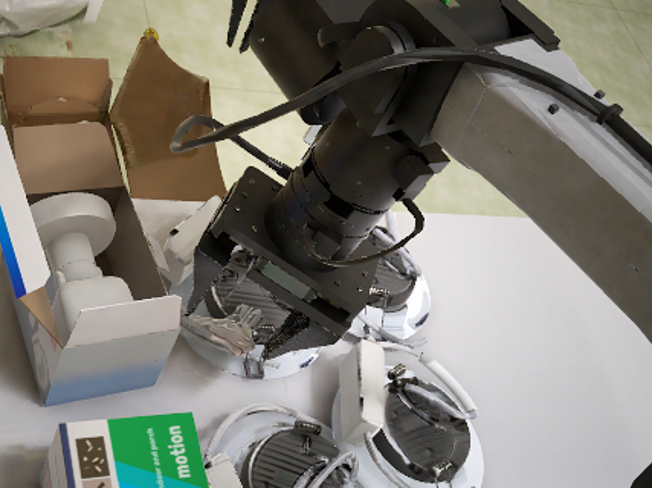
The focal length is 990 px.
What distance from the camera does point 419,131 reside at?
48.3cm

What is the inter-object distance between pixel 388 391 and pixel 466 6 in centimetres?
31.0

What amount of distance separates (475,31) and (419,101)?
43 mm

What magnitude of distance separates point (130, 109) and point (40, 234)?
64.4cm

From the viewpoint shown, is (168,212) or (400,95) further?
(168,212)

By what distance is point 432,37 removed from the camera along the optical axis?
0.459m

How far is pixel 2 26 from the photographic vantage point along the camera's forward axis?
158.5 centimetres

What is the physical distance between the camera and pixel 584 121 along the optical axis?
43.8cm

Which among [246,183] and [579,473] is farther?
[579,473]

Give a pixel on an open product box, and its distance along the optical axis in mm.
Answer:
(118, 345), 600 mm

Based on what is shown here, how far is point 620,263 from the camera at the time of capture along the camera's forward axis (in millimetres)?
425

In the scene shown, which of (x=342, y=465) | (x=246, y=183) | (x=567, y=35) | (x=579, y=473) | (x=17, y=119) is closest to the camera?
(x=246, y=183)

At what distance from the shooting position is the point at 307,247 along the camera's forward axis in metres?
0.551

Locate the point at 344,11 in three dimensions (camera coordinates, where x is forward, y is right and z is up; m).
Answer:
(0.543, 0.010, 0.128)

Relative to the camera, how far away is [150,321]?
0.591m

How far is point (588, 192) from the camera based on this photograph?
0.429 meters

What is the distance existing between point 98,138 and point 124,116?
0.622 meters

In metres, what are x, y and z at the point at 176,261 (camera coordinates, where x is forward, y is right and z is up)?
(0.700, -0.106, -0.012)
